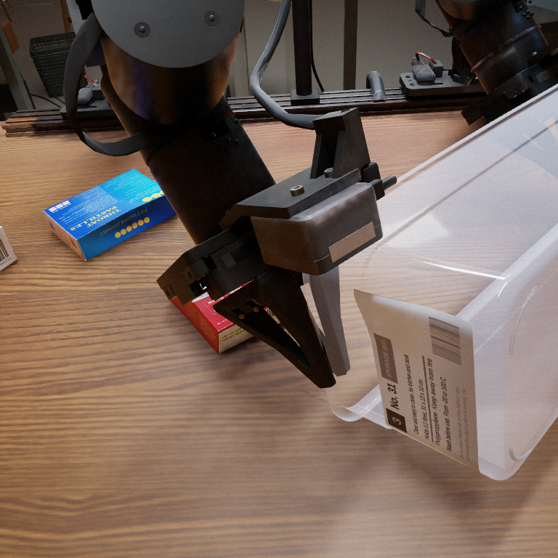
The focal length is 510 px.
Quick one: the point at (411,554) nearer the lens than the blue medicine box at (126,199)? yes
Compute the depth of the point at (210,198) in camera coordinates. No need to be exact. The point at (210,198) sits about 26 cm away.
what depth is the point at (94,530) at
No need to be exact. Close to 30 cm.
